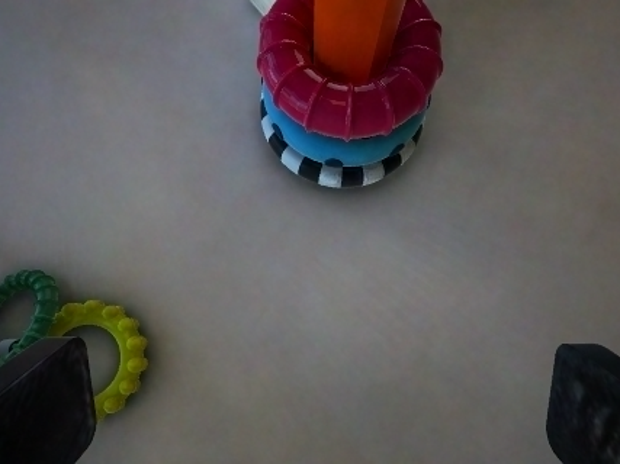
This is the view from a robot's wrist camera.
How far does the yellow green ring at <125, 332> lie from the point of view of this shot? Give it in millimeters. roughly 211 mm
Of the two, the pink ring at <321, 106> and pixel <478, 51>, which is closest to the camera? the pink ring at <321, 106>
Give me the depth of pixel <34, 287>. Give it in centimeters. roughly 20.8 cm
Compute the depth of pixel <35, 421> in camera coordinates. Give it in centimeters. roughly 5.7 cm
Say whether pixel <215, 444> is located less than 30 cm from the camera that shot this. yes
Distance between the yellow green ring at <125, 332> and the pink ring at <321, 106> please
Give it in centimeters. roughly 16.4 cm
